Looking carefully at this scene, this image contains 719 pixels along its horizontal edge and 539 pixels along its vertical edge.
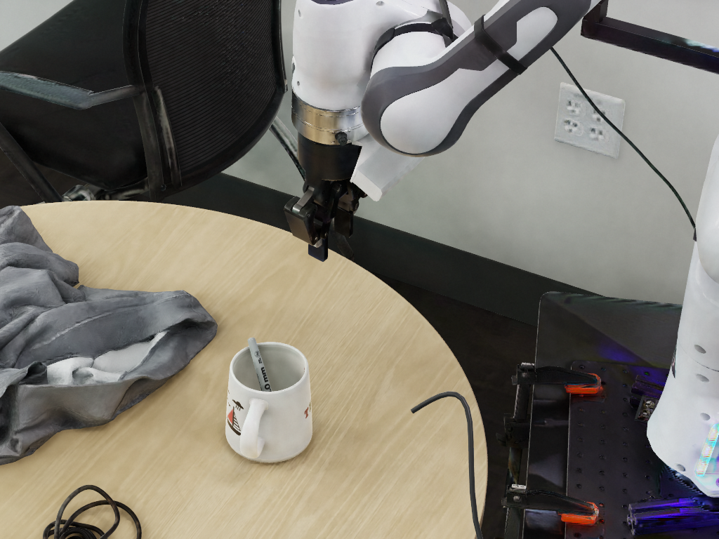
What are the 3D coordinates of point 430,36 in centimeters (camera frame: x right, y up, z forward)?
(6.9, 22.6, 190.5)

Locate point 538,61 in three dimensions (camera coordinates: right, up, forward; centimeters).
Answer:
(30.0, 34.8, 328.9)

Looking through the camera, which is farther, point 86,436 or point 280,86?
point 280,86

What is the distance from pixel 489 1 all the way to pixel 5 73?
81.0 centimetres

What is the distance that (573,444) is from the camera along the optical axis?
2.23 metres

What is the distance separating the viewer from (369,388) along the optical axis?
232.1 cm

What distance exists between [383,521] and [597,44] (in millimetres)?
1298

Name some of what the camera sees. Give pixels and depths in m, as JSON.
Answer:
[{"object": "white mug", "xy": [248, 434], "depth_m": 2.136}, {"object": "grey pen", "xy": [262, 382], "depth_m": 2.208}]

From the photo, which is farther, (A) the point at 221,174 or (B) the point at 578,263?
(A) the point at 221,174

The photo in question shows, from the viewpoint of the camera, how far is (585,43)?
3228 mm

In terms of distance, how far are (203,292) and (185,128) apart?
2.315 ft

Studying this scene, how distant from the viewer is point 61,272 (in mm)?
2387

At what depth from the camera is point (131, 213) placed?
8.432ft

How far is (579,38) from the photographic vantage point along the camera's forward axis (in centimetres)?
322.8

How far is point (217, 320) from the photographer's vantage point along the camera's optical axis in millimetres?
2408

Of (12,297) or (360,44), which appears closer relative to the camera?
(360,44)

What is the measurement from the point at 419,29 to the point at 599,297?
25.78 inches

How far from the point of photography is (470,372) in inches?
137.96
